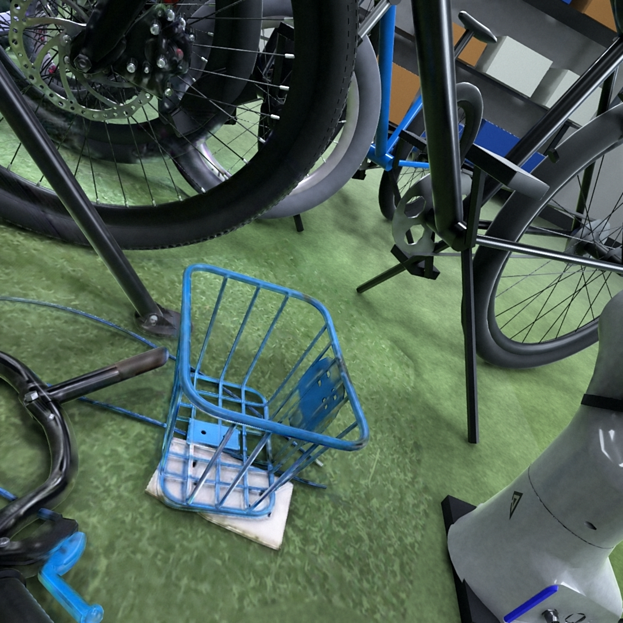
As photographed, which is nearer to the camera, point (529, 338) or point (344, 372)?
point (344, 372)

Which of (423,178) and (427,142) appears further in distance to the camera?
(423,178)

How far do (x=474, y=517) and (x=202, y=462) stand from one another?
1.107ft

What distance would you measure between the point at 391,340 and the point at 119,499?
65.3 cm

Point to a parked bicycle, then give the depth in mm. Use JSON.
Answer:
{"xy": [548, 182], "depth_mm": 798}

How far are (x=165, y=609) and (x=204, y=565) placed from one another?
0.173 feet

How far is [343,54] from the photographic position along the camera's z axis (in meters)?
0.610

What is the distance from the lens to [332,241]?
52.71 inches

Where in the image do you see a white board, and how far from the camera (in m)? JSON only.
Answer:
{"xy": [275, 524], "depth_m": 0.534}

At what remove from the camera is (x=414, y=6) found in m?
0.554

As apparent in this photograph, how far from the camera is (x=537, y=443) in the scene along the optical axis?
0.938 m

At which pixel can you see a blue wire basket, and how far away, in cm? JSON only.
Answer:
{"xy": [300, 412], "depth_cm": 59.1}

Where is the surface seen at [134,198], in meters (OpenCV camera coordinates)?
(-0.370, -0.235, 1.028)

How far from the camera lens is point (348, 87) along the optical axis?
65.2 centimetres

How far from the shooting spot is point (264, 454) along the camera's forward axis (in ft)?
2.020

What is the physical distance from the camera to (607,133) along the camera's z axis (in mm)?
777

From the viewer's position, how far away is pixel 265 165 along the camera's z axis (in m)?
0.733

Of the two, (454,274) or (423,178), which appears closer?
(423,178)

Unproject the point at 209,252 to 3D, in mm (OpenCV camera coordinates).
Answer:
(-203, -117, 982)

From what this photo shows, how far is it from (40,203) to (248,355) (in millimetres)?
389

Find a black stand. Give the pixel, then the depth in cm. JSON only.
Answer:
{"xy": [45, 153], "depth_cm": 52.1}

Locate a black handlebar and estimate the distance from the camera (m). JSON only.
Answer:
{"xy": [59, 545], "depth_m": 0.388}
